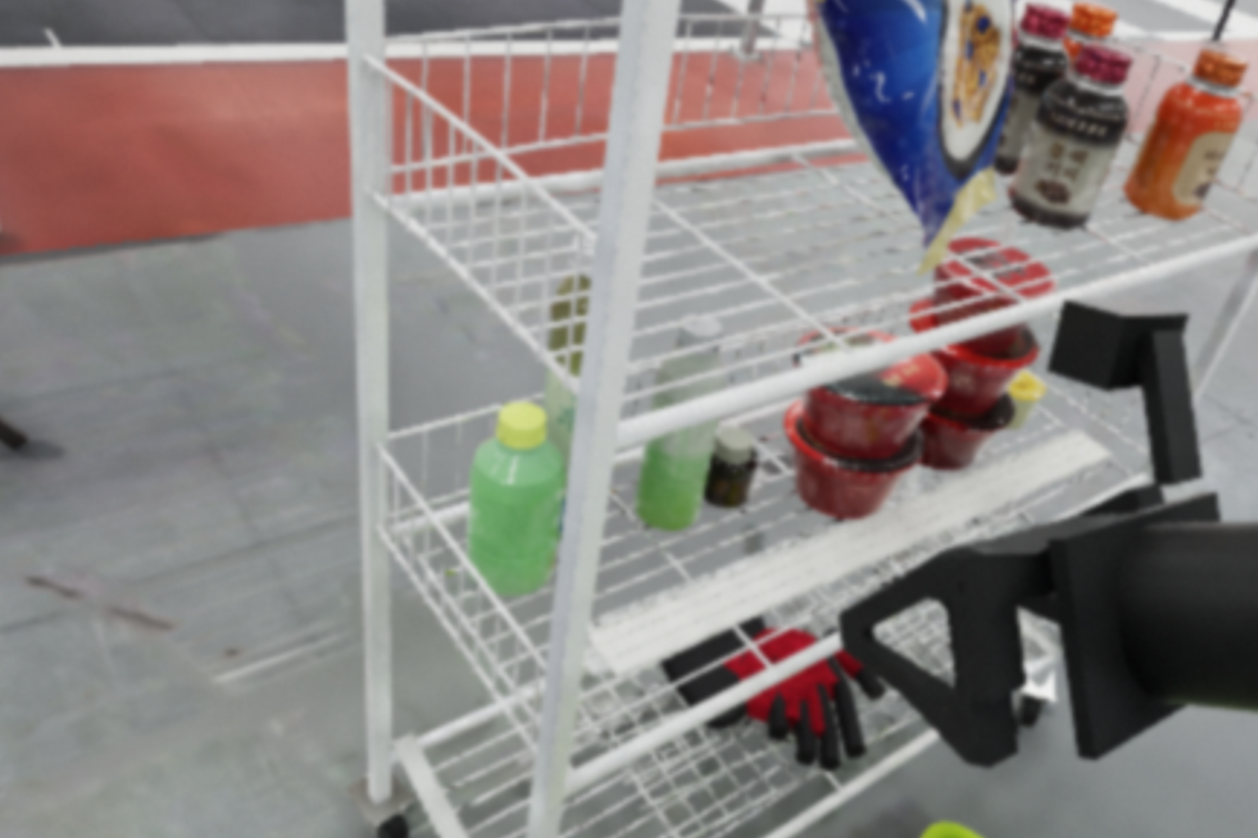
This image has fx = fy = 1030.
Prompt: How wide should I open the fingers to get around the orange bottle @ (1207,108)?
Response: Maybe 0.066 m.

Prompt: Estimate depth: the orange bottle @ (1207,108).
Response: 0.801 m, roughly.

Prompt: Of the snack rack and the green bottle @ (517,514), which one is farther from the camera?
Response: Looks like the green bottle.

